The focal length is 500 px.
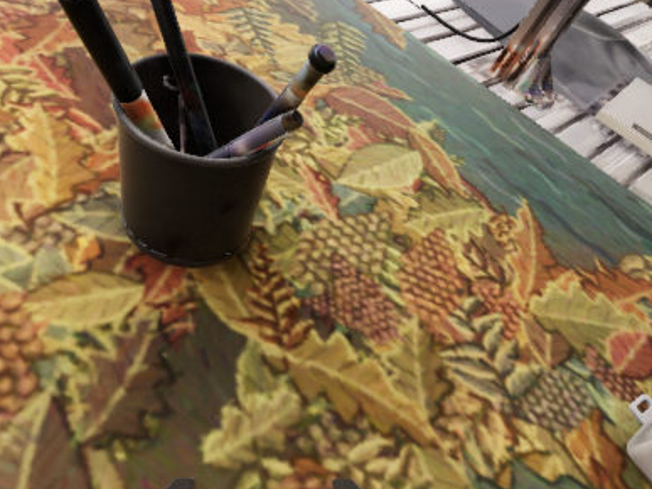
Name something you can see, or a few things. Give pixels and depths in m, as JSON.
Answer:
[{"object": "black pen", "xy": [186, 85], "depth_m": 0.257}, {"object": "marker", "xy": [113, 56], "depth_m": 0.208}]

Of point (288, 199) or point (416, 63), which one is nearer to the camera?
point (288, 199)

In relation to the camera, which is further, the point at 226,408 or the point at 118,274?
the point at 118,274

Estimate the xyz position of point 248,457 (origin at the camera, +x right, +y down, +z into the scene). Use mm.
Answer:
(-36, 98, 216)

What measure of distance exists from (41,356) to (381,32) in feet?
1.507

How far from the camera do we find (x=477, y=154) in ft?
1.469

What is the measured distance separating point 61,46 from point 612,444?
1.476 feet

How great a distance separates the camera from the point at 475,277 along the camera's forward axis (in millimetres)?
346

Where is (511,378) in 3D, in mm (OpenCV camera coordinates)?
(108, 80, 298)

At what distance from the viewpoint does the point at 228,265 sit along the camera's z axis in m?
0.285

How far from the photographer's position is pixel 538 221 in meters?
0.411

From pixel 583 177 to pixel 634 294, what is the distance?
0.129m

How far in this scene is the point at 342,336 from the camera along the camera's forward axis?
0.278 metres

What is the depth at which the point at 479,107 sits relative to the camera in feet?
1.649

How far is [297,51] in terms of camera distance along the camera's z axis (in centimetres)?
46.7

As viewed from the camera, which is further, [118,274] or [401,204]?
[401,204]

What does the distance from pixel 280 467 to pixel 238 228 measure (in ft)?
0.411

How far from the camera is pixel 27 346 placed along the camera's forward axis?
0.706 feet
